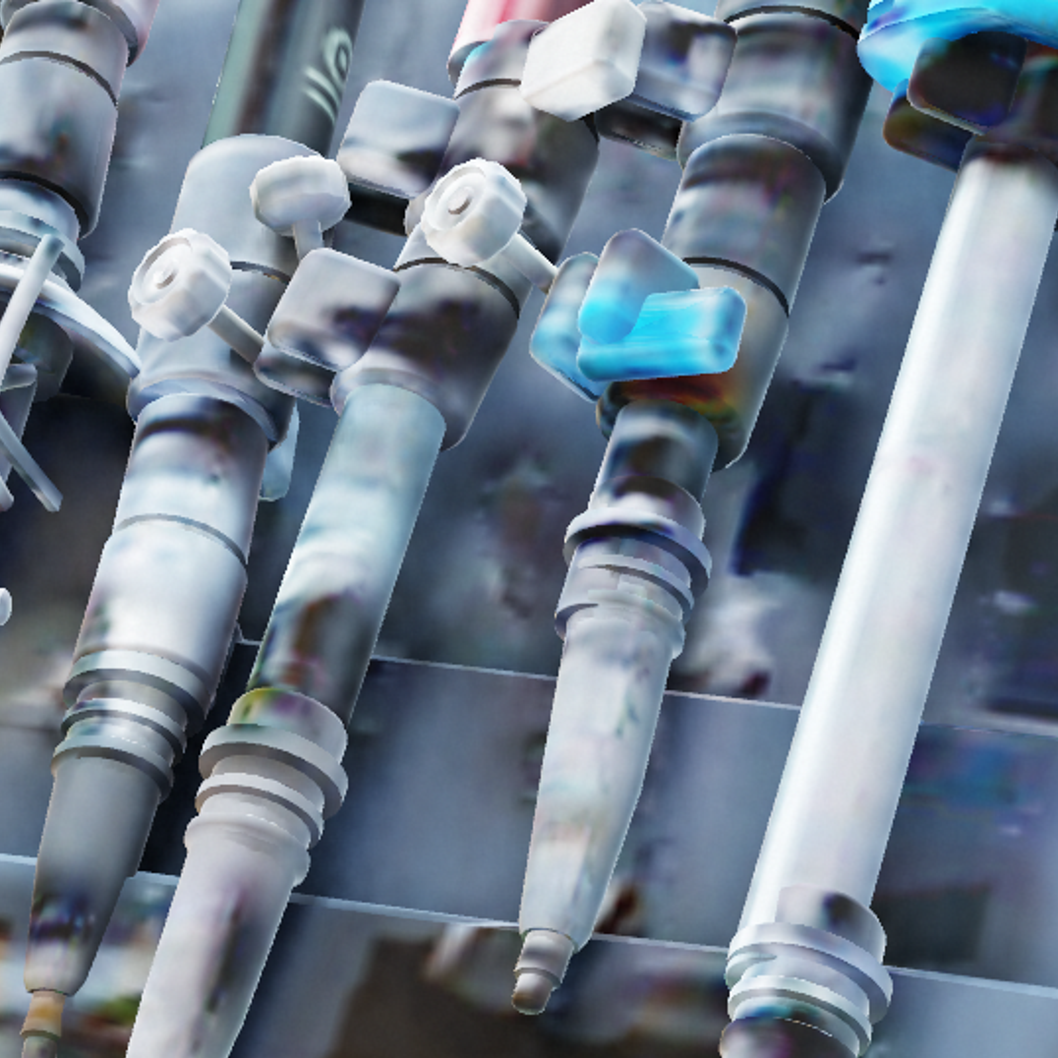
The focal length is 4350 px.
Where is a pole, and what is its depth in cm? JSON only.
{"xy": [168, 598], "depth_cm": 54.8}
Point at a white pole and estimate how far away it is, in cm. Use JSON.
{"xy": [1037, 160], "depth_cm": 55.9}
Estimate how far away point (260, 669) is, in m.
0.538
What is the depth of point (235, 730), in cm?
52.9
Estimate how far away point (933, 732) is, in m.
0.547
